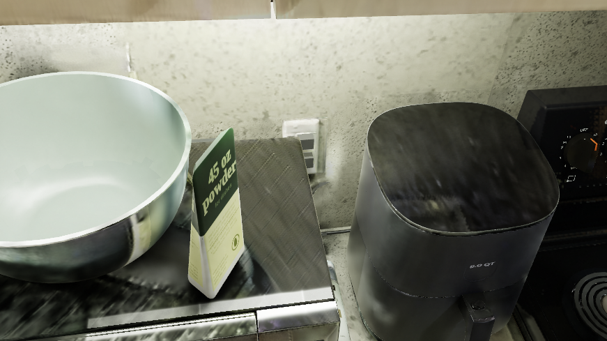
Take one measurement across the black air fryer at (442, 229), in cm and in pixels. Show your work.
True size ≈ 27.5 cm
Edges: (356, 193), (531, 266)
Size in pixels = √((531 − 356)² + (266 − 193)²) = 190 px
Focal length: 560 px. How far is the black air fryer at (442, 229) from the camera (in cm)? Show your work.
Distance from the camera = focal length × true size / size in pixels = 560 × 27.5 / 190 = 81.1 cm
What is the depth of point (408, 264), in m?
0.755
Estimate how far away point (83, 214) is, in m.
0.675
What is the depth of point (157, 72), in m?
0.755
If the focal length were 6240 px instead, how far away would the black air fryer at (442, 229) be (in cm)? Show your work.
Distance from the camera = focal length × true size / size in pixels = 6240 × 27.5 / 190 = 903.2 cm
